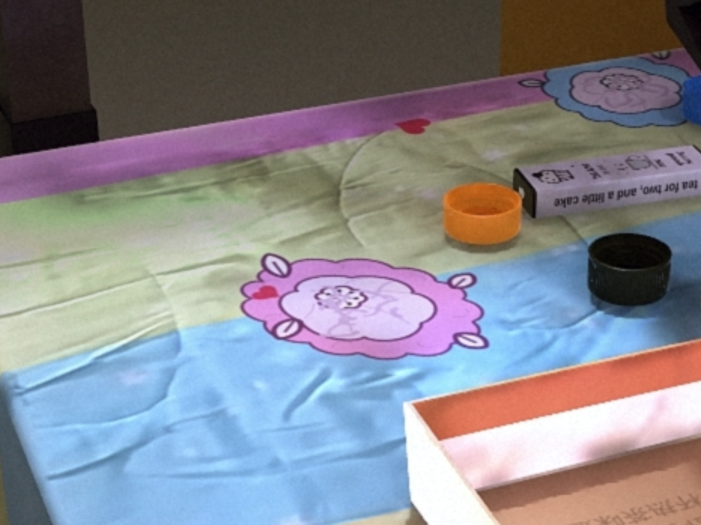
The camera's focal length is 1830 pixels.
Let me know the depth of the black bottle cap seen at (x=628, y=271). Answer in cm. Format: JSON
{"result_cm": 65.5}

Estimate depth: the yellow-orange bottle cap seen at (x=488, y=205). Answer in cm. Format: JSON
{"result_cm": 73.1}

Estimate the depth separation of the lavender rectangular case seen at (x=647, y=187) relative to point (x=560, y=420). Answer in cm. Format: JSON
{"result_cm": 17.0}

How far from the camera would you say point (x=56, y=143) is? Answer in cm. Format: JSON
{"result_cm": 104.3}

